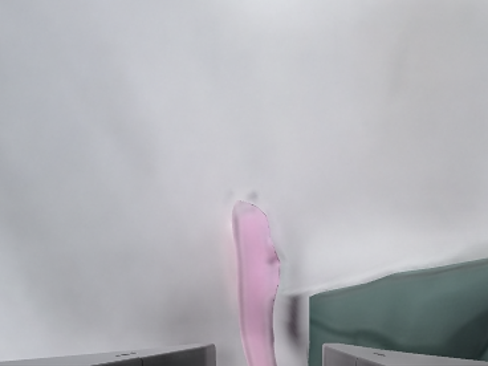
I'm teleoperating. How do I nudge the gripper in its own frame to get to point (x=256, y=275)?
left 5 mm; up 14 mm; forward 25 mm

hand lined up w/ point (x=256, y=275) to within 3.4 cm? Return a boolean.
true

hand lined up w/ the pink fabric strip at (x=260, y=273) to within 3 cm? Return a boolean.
true

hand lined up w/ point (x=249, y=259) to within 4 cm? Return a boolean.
true

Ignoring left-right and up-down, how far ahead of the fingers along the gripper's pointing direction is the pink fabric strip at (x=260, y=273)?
25 mm

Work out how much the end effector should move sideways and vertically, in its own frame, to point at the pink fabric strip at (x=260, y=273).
left 4 mm; up 14 mm

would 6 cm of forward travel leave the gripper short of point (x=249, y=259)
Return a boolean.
false

